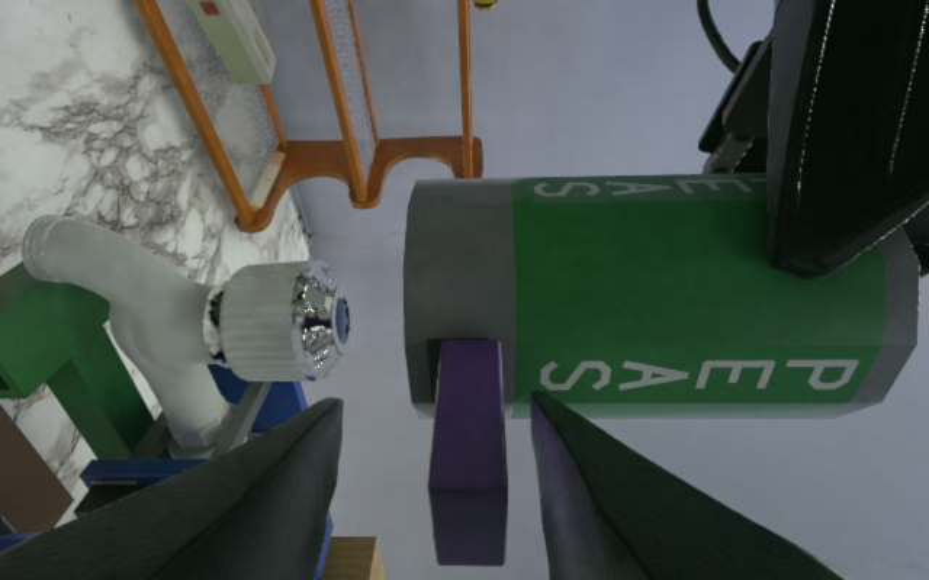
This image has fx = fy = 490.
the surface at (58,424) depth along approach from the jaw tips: 9 in
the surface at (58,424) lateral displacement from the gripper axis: 11 in to the left
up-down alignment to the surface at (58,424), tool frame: 3 in down
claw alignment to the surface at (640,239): 2 in to the right, then 2 in up
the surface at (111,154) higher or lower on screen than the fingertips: higher
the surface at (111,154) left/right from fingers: 11 in to the left
